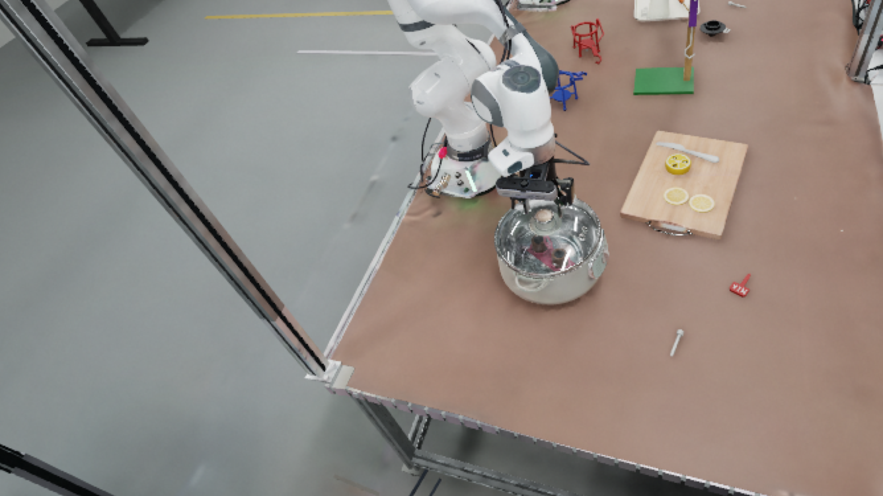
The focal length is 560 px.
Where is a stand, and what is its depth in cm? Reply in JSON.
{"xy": [680, 82], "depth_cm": 174.4}
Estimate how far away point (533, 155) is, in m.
1.06
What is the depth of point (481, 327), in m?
1.31
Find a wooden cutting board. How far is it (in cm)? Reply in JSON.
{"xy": [676, 217], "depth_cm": 138.6}
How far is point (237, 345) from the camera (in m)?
2.35
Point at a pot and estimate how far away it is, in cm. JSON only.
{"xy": [524, 287], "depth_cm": 121.3}
